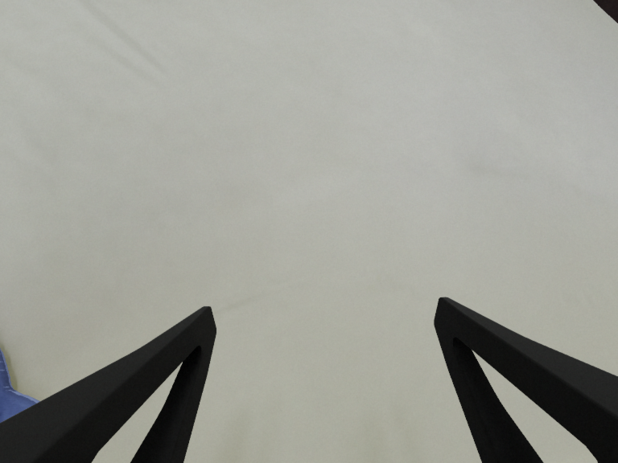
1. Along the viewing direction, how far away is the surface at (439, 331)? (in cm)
10.6cm
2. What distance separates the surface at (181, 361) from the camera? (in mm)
87mm
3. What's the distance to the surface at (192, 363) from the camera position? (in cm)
9.9cm
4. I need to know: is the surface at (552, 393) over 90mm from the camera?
no
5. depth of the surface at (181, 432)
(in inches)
3.4in
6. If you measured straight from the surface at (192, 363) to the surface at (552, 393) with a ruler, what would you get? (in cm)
10.1cm
